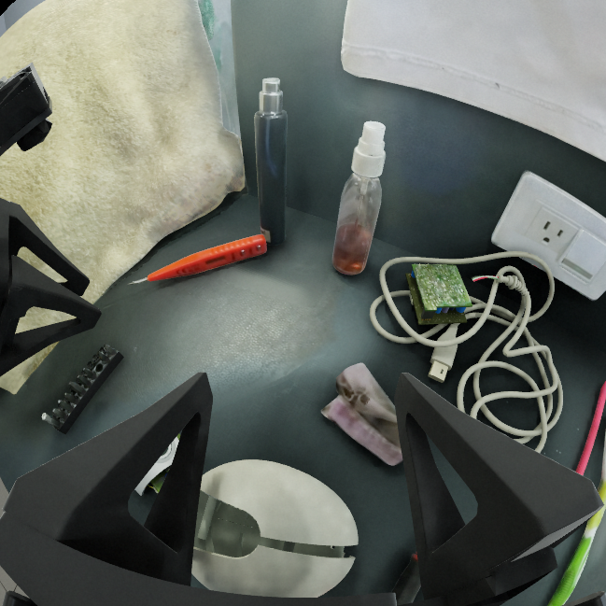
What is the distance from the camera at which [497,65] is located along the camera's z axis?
0.368 ft

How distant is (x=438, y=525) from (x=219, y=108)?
0.38 metres

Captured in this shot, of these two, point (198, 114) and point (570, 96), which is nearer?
point (570, 96)

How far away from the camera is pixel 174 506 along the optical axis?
74mm

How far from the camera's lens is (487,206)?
0.682 ft

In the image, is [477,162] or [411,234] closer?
[477,162]

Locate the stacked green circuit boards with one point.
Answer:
[432,284]

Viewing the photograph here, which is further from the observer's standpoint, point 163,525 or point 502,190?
point 502,190

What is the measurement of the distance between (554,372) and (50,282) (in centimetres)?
34.1

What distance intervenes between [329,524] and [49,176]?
1.012 feet

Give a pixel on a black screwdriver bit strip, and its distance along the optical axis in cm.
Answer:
[77,393], 18.3 cm

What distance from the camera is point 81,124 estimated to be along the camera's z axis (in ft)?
0.59

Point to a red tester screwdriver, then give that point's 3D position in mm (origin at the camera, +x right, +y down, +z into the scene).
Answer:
[249,246], at (-49, -52, 269)

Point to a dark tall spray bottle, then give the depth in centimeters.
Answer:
(267,170), 22.7 centimeters

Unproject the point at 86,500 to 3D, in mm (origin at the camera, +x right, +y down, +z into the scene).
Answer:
(-39, 34, 35)

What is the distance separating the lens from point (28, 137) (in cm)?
7.3

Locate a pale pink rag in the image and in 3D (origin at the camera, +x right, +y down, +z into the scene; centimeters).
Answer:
[376, 414], at (4.6, 6.9, 17.6)

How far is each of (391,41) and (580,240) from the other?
0.20m

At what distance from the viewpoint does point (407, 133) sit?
20.6cm

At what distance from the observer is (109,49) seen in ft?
0.51

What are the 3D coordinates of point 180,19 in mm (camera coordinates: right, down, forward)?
(-121, -271, 182)

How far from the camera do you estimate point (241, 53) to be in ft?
0.71

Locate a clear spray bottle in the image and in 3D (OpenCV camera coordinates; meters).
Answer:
(347,251), at (0.036, -0.042, 0.243)
